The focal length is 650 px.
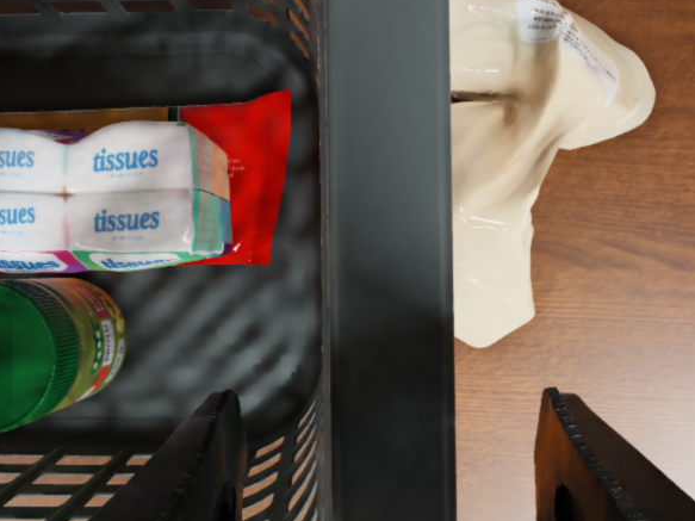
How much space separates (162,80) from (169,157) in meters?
0.122

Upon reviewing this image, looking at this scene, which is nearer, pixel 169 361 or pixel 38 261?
pixel 38 261

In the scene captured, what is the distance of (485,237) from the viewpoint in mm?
319

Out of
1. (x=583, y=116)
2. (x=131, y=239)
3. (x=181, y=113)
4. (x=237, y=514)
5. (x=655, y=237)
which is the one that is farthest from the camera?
(x=655, y=237)

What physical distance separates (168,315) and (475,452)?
0.191m

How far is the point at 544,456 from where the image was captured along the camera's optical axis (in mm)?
91

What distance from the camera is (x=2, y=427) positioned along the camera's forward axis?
27.7 cm

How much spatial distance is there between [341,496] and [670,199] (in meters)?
0.336

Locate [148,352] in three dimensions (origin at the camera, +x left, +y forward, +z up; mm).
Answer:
(110, 359, -51)

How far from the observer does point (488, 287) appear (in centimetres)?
33.8

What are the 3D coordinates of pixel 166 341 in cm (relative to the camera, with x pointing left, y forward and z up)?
(10.0, 35.9, -4.5)

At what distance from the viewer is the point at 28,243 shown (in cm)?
26.8

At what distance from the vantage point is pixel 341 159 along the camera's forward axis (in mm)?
100

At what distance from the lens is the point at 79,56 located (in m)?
0.363

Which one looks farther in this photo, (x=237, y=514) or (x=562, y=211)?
(x=562, y=211)

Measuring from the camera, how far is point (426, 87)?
10.0 centimetres

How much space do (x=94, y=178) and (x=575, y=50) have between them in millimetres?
221

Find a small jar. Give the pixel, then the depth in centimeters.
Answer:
[103, 365], 32.6 centimeters
